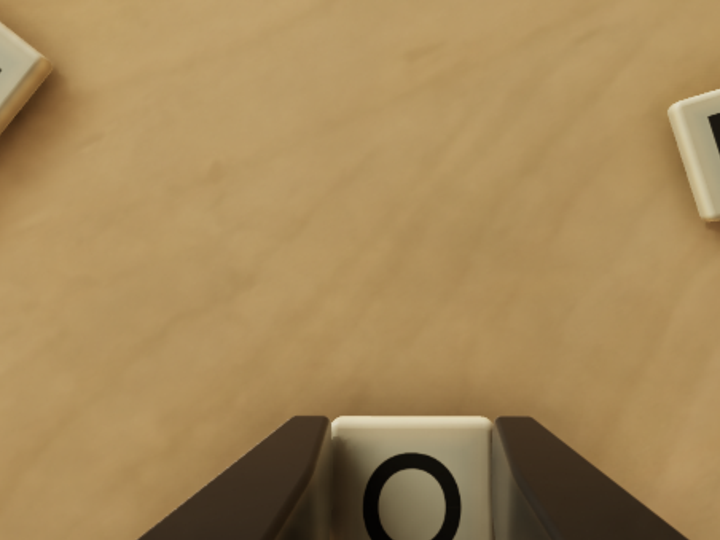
Input: 7 centimeters — is the spot at pixel [155, 258] closer than that to the camera? True or false?
Output: false
Input: What depth would a depth sensor at the camera report for the spot at pixel [120, 233]? Give it in cm.
Output: 11.4
Input: Quick one: depth of the spot at pixel [206, 349]? Give it in cm.
Output: 11.3
Input: Compute the depth of the spot at pixel [630, 309] in camera coordinates. Give it in cm.
Output: 10.8
Input: How far off is the spot at pixel [5, 19] from whoever took this picture? Give it in cm.
Output: 11.4
